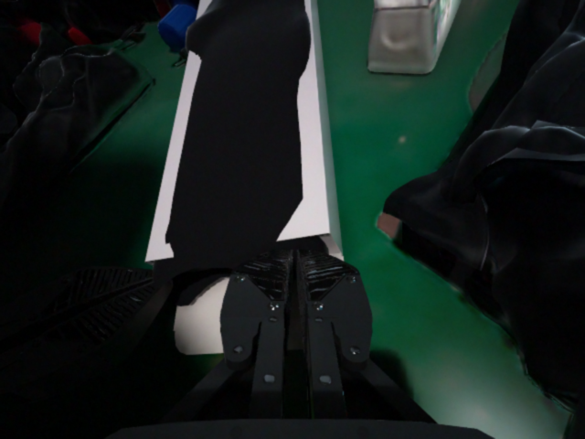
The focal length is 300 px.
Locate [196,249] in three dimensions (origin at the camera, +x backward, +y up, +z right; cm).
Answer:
(-18.7, -1.8, -5.9)

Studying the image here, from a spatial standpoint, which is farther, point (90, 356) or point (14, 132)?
point (14, 132)

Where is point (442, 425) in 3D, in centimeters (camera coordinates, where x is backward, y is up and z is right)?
(-5.8, -3.9, 2.9)

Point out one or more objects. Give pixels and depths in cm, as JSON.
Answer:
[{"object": "long white box", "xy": [316, 162], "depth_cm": 18.9}, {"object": "crumpled black bag", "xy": [71, 74], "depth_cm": 33.8}]

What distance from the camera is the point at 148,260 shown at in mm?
199

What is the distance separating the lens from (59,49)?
1.270ft

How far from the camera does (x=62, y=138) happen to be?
0.340 meters

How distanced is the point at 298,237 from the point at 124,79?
12.37 inches

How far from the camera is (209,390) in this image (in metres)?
0.086

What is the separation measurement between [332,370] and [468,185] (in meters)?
0.098

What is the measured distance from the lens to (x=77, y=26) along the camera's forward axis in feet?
1.477

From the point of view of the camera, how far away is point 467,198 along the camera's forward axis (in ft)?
0.455

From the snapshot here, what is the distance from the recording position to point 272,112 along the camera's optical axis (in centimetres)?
21.8

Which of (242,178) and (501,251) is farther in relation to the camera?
(242,178)

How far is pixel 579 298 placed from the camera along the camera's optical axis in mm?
91

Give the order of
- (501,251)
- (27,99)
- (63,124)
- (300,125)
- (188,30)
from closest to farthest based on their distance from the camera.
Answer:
1. (501,251)
2. (300,125)
3. (188,30)
4. (63,124)
5. (27,99)

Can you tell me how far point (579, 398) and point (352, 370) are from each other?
12.1cm

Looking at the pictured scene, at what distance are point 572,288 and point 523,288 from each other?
0.022m
